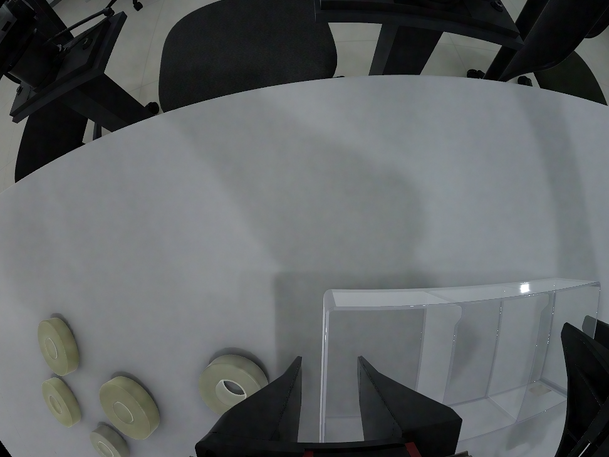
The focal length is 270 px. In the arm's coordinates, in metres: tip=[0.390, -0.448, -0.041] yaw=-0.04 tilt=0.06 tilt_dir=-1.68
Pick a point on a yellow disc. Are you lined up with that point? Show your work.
Yellow disc: at (123, 394)
Spot straight below the gripper: (328, 357)
Offset right in the image ≈ -0.166 m
Offset up in the image ≈ -0.051 m
Image right, in the arm's axes = (cos(yaw), sin(yaw)) = (cos(-0.04), sin(-0.04)) = (0.999, -0.040)
Image up, in the arm's axes = (-sin(yaw), cos(yaw)) = (0.040, 0.999)
Move = offset right * image right + offset up * image up = -0.166 * (0.999, -0.040) + (-0.051) * (0.040, 0.999) = (-0.168, -0.044) m
Target = tip + move = (0.390, -0.448) + (-0.168, -0.044) = (0.222, -0.492) m
Length of the move = sqrt((-0.168)^2 + (-0.044)^2) = 0.174 m
Lined up (within 0.02 m)? 0.174 >= 0.02, so no
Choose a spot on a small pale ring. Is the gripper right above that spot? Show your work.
Small pale ring: at (113, 438)
Spot straight below the gripper: (328, 357)
Offset right in the image ≈ -0.213 m
Offset up in the image ≈ -0.126 m
Image right, in the arm's axes = (cos(yaw), sin(yaw)) = (cos(-0.04), sin(-0.04)) = (0.999, -0.040)
Image up, in the arm's axes = (-sin(yaw), cos(yaw)) = (0.040, 0.999)
Move = offset right * image right + offset up * image up = -0.213 * (0.999, -0.040) + (-0.126) * (0.040, 0.999) = (-0.218, -0.117) m
Target = tip + move = (0.390, -0.448) + (-0.218, -0.117) = (0.172, -0.565) m
Length of the move = sqrt((-0.218)^2 + (-0.117)^2) = 0.247 m
Lined up (within 0.02 m)? 0.247 >= 0.02, so no
